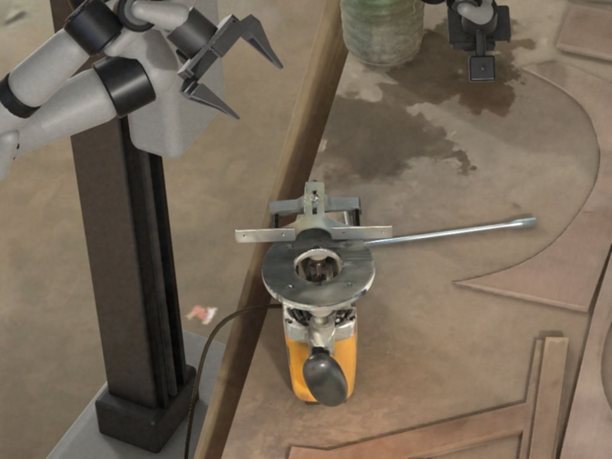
**Depth estimate for the brown curved wooden offcut at pixel (551, 278), please. [m]**
The camera is 3.53 meters from the brown curved wooden offcut at pixel (551, 278).

**The spot at pixel (534, 242) vs the spot at pixel (31, 93), which is nearer the lens?**
The spot at pixel (31, 93), it seems.

**Please compute the straight-line distance between the spot at pixel (11, 454) and the brown curved wooden offcut at pixel (551, 278). [m]**
It's about 1.31 meters.

